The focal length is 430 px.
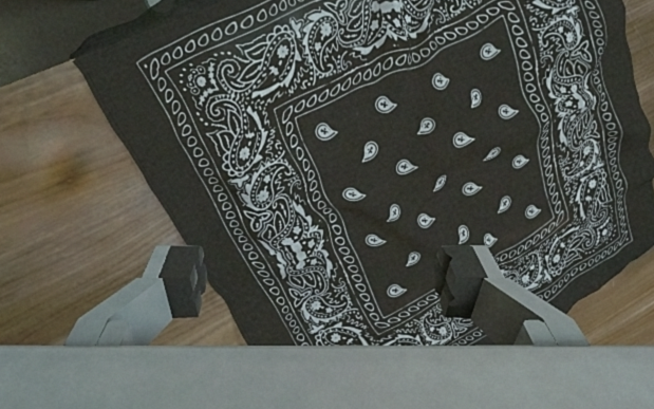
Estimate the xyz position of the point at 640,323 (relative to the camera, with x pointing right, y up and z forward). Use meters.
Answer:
(0.454, -0.176, 0.651)

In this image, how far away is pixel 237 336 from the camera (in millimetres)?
443

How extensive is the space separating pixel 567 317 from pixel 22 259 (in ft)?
1.348

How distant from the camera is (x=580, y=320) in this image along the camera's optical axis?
608 mm

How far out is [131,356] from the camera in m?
0.090

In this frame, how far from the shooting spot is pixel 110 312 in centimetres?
11.0

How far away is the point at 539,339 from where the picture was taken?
10.9 centimetres

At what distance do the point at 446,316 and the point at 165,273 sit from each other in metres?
0.088

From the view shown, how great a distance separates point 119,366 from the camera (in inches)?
3.45

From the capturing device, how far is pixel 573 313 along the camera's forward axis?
60.0 centimetres

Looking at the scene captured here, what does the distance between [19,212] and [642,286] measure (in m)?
0.770

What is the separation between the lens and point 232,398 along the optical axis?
0.083m

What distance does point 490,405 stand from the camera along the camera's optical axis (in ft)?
0.280

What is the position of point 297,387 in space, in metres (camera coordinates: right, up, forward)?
(-0.006, -0.037, 0.086)

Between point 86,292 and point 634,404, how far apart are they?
41.3 cm

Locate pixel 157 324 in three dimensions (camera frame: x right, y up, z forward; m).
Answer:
(-0.052, -0.037, 0.127)
